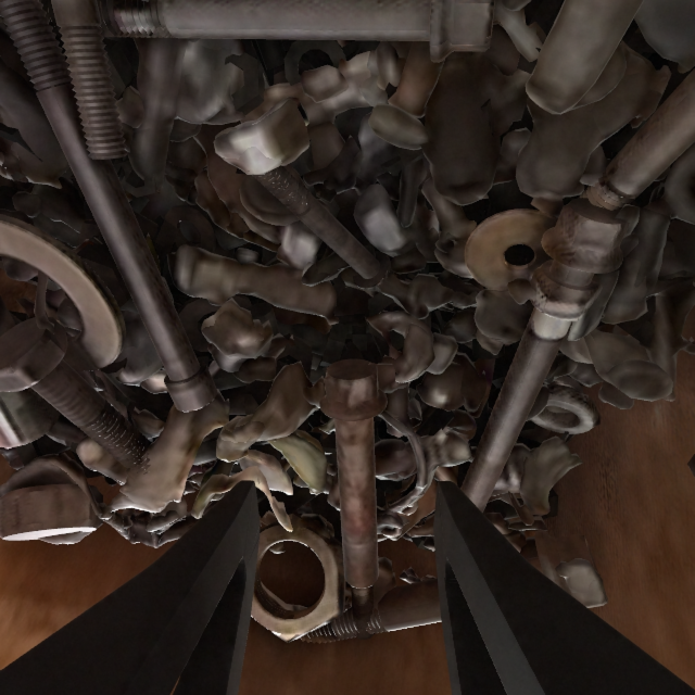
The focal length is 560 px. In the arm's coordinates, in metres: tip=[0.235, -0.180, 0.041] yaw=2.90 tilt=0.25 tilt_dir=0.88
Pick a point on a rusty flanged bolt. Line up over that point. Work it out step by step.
Rusty flanged bolt: at (358, 382)
Going straight down, the gripper lands at: (362, 392)
Offset right in the picture ~ -0.001 m
Offset up in the picture ~ 0.003 m
Picture right, in the arm's axes = (cos(yaw), sin(yaw)) = (cos(2.90), sin(2.90)) = (-0.971, 0.239)
Picture up, in the arm's axes = (-sin(yaw), cos(yaw)) = (-0.239, -0.971)
Move = offset right * picture right + offset up * picture up = -0.001 * (-0.971, 0.239) + 0.003 * (-0.239, -0.971) = (0.000, -0.003) m
Target = tip + move = (0.235, -0.180) + (0.000, -0.003) = (0.235, -0.183) m
Length of the move = sqrt(0.000**2 + (-0.003)**2) = 0.003 m
Lined up already (within 0.02 m)? 0.003 < 0.02, so yes
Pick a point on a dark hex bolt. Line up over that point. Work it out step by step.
Dark hex bolt: at (21, 353)
Going straight down, the gripper lands at: (362, 392)
Offset right in the picture ~ -0.073 m
Offset up in the picture ~ 0.018 m
Picture right, in the arm's axes = (cos(yaw), sin(yaw)) = (cos(2.90), sin(2.90)) = (-0.971, 0.239)
Picture up, in the arm's axes = (-sin(yaw), cos(yaw)) = (-0.239, -0.971)
Move = offset right * picture right + offset up * picture up = -0.073 * (-0.971, 0.239) + 0.018 * (-0.239, -0.971) = (0.067, -0.035) m
Target = tip + move = (0.235, -0.180) + (0.067, -0.035) = (0.302, -0.215) m
Length of the move = sqrt(0.067**2 + (-0.035)**2) = 0.076 m
Lined up already (within 0.02 m)? 0.076 >= 0.02, so no
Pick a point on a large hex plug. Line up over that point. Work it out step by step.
Large hex plug: at (36, 513)
Going straight down, the gripper lands at: (362, 392)
Offset right in the picture ~ -0.086 m
Offset up in the picture ~ -0.032 m
Picture right, in the arm's axes = (cos(yaw), sin(yaw)) = (cos(2.90), sin(2.90)) = (-0.971, 0.239)
Picture up, in the arm's axes = (-sin(yaw), cos(yaw)) = (-0.239, -0.971)
Move = offset right * picture right + offset up * picture up = -0.086 * (-0.971, 0.239) + (-0.032) * (-0.239, -0.971) = (0.091, 0.011) m
Target = tip + move = (0.235, -0.180) + (0.091, 0.011) = (0.326, -0.169) m
Length of the move = sqrt(0.091**2 + 0.011**2) = 0.092 m
Lined up already (within 0.02 m)? 0.092 >= 0.02, so no
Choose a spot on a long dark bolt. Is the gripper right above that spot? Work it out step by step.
Long dark bolt: at (188, 389)
Going straight down, the gripper lands at: (362, 392)
Offset right in the picture ~ -0.044 m
Offset up in the picture ~ -0.002 m
Picture right, in the arm's axes = (cos(yaw), sin(yaw)) = (cos(2.90), sin(2.90)) = (-0.971, 0.239)
Picture up, in the arm's axes = (-sin(yaw), cos(yaw)) = (-0.239, -0.971)
Move = offset right * picture right + offset up * picture up = -0.044 * (-0.971, 0.239) + (-0.002) * (-0.239, -0.971) = (0.043, -0.009) m
Target = tip + move = (0.235, -0.180) + (0.043, -0.009) = (0.278, -0.189) m
Length of the move = sqrt(0.043**2 + (-0.009)**2) = 0.044 m
Lined up (within 0.02 m)? 0.044 >= 0.02, so no
